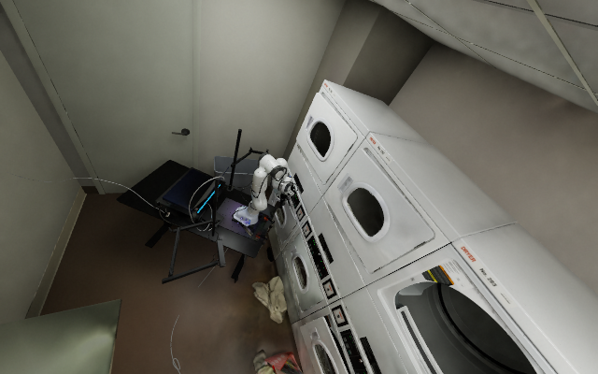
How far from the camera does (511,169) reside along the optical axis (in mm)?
1222

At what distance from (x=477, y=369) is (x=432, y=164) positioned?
3.835 ft

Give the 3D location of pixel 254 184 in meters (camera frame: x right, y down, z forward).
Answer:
(-0.322, -0.017, 1.403)

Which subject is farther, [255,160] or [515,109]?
[255,160]

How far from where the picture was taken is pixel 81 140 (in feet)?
5.802

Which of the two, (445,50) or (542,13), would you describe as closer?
(542,13)

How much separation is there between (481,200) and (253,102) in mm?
2015

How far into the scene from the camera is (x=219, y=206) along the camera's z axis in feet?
5.989

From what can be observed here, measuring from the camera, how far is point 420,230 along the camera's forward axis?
0.875 metres

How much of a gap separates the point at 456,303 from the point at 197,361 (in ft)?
6.835

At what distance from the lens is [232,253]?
7.730 ft

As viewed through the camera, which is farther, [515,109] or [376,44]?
[376,44]

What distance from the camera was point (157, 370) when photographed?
1543 millimetres

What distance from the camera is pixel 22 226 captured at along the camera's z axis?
54.63 inches

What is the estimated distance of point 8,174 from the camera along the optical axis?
4.216 feet

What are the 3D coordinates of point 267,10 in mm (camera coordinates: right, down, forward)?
(-244, -1370, 1503)

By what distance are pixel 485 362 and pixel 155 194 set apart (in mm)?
2568
